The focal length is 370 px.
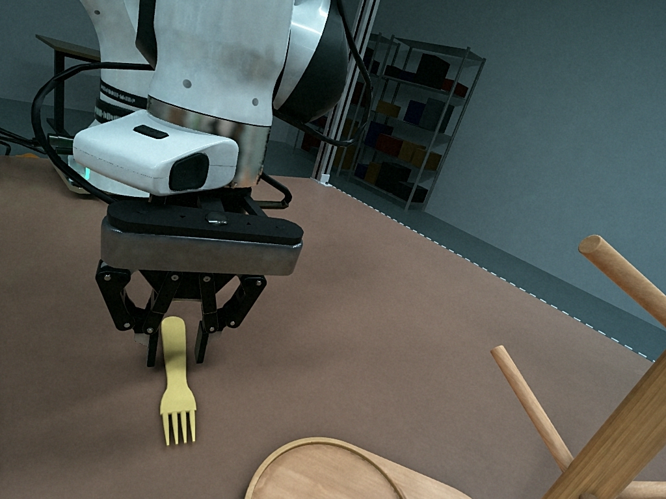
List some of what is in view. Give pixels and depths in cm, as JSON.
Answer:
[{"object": "yellow fork", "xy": [175, 391], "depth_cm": 32.9}]

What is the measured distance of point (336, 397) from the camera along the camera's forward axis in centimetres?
38.7

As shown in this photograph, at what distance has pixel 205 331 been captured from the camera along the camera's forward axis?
35.1 centimetres

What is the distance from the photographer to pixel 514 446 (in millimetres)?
397

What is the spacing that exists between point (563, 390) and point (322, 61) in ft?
1.744

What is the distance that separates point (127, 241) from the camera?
20.6 cm

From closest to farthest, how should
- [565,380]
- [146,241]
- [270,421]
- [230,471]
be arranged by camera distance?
[146,241]
[230,471]
[270,421]
[565,380]

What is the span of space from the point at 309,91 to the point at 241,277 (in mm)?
181

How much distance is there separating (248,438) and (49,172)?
0.658 metres

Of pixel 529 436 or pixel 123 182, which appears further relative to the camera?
pixel 529 436

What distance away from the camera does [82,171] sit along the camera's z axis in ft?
2.132

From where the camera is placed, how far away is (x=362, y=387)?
41.1cm

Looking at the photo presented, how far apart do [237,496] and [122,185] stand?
0.544 m

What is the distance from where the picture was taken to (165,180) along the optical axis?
21.4 cm

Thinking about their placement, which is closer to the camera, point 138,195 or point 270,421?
point 270,421

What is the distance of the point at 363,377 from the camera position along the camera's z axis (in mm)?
426

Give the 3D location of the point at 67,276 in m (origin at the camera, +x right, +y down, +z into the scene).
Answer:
(-0.312, 0.032, 0.437)

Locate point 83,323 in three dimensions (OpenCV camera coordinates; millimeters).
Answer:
(-253, 75, 378)
